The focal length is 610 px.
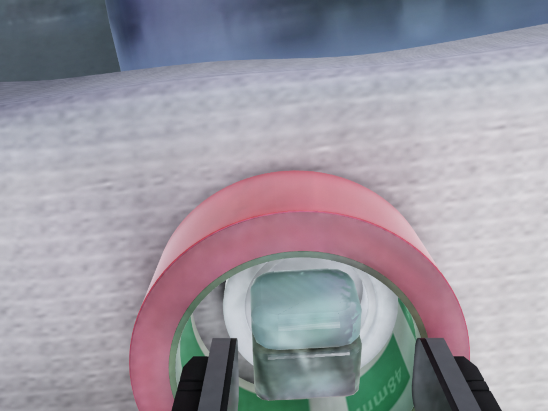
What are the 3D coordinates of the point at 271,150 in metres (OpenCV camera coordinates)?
(-0.001, -0.019, 0.207)

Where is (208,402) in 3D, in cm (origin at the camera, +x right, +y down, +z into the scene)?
(-1.5, 4.5, 14.0)

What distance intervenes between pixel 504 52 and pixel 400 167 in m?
0.051

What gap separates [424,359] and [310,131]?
8.3 centimetres

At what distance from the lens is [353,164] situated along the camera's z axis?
20.9cm

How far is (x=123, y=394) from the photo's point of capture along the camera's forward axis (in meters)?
0.238

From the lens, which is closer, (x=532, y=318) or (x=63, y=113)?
(x=63, y=113)

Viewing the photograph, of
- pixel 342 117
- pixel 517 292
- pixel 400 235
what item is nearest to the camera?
pixel 400 235

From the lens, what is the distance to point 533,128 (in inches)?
8.11

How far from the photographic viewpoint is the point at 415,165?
210mm

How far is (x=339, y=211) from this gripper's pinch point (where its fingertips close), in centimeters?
4.5

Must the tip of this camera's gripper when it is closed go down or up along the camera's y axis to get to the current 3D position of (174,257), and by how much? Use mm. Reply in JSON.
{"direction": "up", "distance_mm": 32}

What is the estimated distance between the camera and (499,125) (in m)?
0.205

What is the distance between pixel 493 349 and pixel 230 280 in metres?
0.107

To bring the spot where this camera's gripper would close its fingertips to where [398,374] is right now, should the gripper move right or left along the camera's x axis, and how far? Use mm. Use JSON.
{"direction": "right", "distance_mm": 28}

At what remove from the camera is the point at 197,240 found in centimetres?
17.4

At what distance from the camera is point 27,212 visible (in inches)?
8.39

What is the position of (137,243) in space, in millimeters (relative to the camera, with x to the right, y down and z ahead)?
(-49, 14, 218)

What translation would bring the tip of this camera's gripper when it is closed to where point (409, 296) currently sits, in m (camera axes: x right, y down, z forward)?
(0.025, -0.020, 0.008)

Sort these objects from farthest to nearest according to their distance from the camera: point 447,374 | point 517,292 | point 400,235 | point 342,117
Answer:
point 517,292 > point 342,117 > point 400,235 > point 447,374

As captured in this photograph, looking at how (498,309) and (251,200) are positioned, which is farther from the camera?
(498,309)

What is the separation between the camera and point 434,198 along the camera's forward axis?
0.702 ft

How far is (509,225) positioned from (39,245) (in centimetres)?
16.7

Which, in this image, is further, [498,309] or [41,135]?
[498,309]

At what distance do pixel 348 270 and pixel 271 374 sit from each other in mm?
62

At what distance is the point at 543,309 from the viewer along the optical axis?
0.230 m

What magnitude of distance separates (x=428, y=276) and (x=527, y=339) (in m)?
0.084
